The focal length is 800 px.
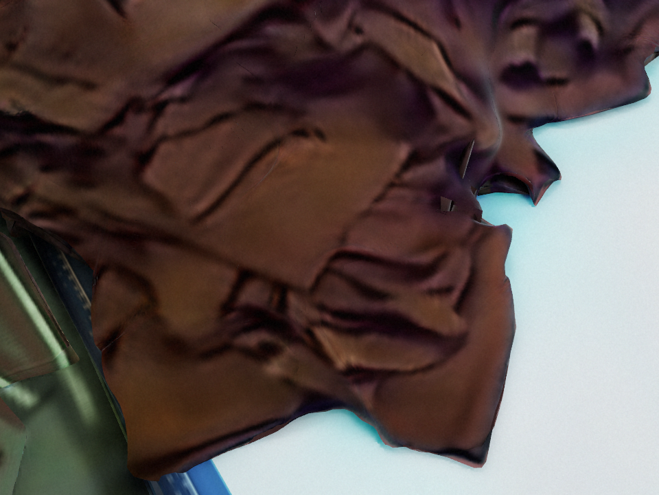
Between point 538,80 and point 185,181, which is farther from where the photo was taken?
point 538,80

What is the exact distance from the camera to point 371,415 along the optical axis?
0.35m

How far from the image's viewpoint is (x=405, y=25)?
0.40 m

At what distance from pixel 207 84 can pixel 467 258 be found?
6.35 inches

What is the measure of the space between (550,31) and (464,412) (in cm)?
25.0

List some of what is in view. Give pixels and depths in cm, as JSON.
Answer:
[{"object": "crumpled brown fabric", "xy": [360, 90], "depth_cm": 39.4}]

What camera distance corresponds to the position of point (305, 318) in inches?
14.41

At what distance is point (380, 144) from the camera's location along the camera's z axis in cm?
38.2

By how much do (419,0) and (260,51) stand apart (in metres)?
0.09

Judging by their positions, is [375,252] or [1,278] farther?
[1,278]

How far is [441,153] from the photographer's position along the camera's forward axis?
37.9 cm

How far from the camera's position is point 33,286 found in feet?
1.52

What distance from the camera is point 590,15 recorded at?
487mm

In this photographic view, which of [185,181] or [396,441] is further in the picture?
[185,181]

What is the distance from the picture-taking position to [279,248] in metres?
0.38

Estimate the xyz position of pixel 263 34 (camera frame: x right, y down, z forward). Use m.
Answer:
(-0.033, -0.106, 0.398)

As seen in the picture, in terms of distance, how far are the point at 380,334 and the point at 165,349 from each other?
107 mm

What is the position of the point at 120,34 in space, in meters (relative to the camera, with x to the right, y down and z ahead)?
(-0.111, -0.114, 0.421)
